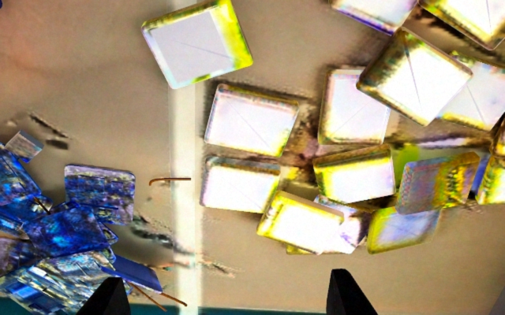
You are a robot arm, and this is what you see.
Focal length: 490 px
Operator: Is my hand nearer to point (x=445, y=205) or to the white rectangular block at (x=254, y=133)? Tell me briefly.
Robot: The white rectangular block at (x=254, y=133) is nearer.
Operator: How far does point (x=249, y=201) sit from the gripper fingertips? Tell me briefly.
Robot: I estimate 0.110 meters.
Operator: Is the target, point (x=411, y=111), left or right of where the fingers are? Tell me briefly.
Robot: The answer is right.
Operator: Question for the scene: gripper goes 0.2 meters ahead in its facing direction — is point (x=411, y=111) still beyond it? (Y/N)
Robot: N
